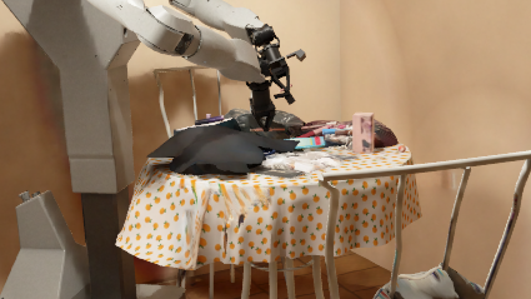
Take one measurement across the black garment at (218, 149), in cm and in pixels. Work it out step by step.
Physical size ~ 44.0 cm
Opposite edges: (152, 151), (294, 148)
Apparent size = sqrt((294 - 152)**2 + (151 - 148)**2) = 142 px
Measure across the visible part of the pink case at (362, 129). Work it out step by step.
Physical size ~ 12.3 cm
Opposite edges: (362, 112), (362, 153)
Apparent size = 153 - 112 = 41 px
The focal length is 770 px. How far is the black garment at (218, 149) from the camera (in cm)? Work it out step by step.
Distance = focal length * physical size / apparent size = 770 * 44.0 / 142 = 238.6 cm
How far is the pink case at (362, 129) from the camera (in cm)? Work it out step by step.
Distance = focal length * physical size / apparent size = 770 * 12.3 / 41 = 231.0 cm
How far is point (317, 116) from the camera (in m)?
3.711
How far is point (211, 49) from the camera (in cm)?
213.7
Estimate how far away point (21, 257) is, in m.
2.580
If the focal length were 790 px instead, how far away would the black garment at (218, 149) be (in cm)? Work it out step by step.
Distance = focal length * physical size / apparent size = 790 * 44.0 / 142 = 244.8 cm
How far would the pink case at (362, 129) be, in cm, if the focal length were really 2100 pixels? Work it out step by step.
Distance = focal length * physical size / apparent size = 2100 * 12.3 / 41 = 630.0 cm
